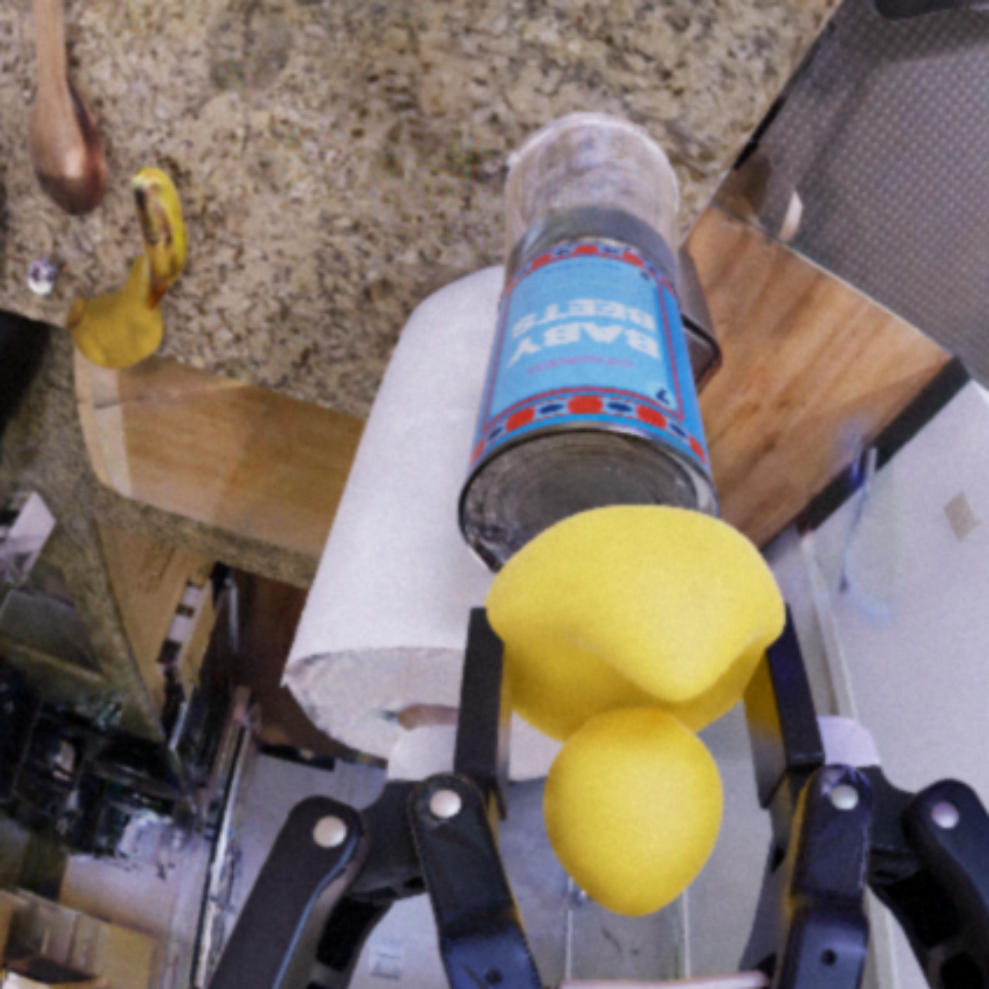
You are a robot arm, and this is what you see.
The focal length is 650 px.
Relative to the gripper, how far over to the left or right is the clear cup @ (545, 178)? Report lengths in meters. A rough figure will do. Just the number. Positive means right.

-0.03

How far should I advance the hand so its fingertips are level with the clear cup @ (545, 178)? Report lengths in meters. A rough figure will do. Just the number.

0.23

